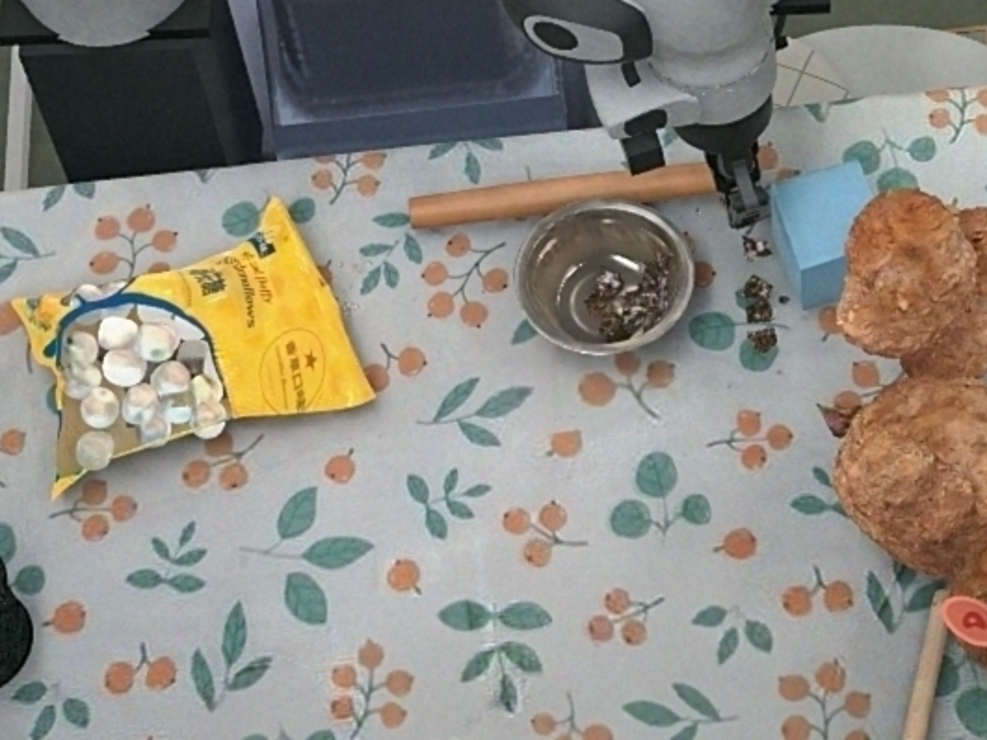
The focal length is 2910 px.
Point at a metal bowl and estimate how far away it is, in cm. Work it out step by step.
Position in the image: (560, 277)
Edges: (513, 276), (695, 276)
Apparent size = 695 - 513 = 182 px
Physical size ≈ 13.5 cm
Distance from the camera = focal length · physical size / apparent size = 2910 · 13.5 / 182 = 215.9 cm
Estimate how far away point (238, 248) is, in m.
2.188
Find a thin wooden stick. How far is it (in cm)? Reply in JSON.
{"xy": [935, 625], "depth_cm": 204.3}
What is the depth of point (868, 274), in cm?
202.1
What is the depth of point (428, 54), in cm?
244.0
